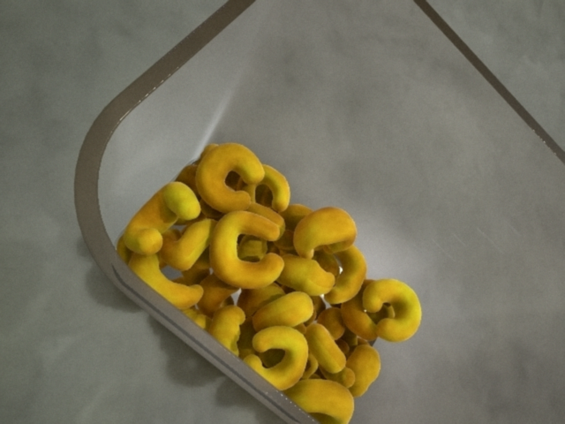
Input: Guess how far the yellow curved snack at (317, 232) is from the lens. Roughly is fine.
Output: Somewhere near 19 cm.
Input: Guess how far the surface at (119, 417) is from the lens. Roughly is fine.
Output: Somewhere near 20 cm.
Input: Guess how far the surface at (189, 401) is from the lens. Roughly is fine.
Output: Somewhere near 21 cm.
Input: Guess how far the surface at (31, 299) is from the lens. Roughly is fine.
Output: Somewhere near 19 cm.
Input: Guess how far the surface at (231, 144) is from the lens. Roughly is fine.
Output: Somewhere near 19 cm.
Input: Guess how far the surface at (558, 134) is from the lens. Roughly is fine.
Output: Somewhere near 36 cm.
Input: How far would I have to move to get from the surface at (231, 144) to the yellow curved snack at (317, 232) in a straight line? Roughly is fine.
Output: Straight line: 6 cm.
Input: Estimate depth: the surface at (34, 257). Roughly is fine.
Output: 20 cm, roughly.
